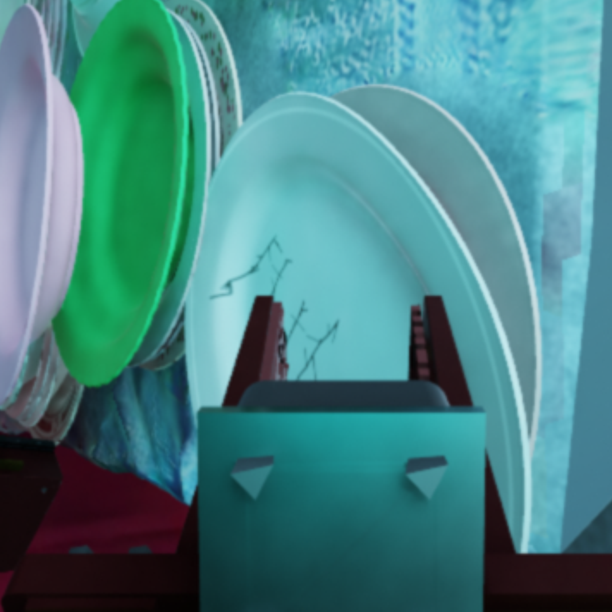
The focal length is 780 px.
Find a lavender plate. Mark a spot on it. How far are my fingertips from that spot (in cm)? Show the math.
Where the fingertips would meet: pixel (348, 338), depth ≈ 17.6 cm
Lavender plate: pixel (24, 203), depth ≈ 51.8 cm
Ahead = object depth - fingertip depth = 51.8 - 17.6 = 34.2 cm
Right of the fingertips ≈ -21.8 cm
Down from the fingertips ≈ -4.7 cm
Total distance = sqrt(ahead^2 + right^2 + down^2) = sqrt(34.2^2 + (-21.8)^2 + (-4.7)^2) = 40.8 cm
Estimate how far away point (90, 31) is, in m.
0.654
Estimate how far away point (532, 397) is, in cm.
23.9
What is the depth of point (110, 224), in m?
0.547
